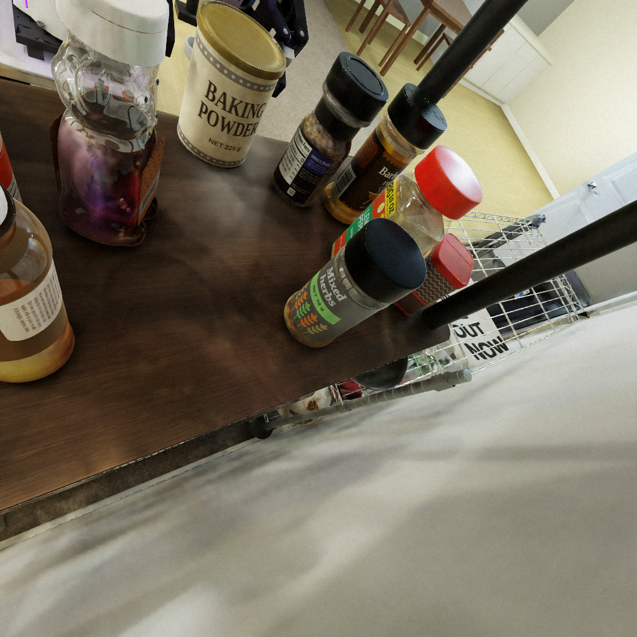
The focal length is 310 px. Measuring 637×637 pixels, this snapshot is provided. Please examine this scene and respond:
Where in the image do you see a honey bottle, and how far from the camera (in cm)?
[116, 196], 18.2 cm

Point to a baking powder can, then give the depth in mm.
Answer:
(217, 136), 278 mm

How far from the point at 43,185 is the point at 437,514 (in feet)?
1.196

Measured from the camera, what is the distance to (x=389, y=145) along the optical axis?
29.7 cm

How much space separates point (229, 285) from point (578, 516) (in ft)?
0.899

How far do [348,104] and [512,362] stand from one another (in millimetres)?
854

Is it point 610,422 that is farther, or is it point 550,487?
point 610,422

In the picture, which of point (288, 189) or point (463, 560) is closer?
point (463, 560)

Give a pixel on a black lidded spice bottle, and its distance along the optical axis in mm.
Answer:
(330, 135), 279 mm

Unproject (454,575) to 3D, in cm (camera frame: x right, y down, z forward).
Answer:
(7.0, 13.3, 16.1)

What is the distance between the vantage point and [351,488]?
1.108ft

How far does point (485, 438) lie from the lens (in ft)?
1.134

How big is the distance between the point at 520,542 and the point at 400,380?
67.7 cm

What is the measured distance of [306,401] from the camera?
3.349ft

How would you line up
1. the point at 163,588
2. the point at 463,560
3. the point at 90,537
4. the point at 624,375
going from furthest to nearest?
the point at 90,537 → the point at 624,375 → the point at 163,588 → the point at 463,560

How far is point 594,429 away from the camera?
0.271 meters

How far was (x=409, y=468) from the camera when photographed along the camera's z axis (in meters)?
0.338

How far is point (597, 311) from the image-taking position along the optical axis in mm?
1041

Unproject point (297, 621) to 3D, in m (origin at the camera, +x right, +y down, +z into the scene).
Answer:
(-0.011, 0.163, 0.167)

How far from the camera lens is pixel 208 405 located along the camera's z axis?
21.7cm
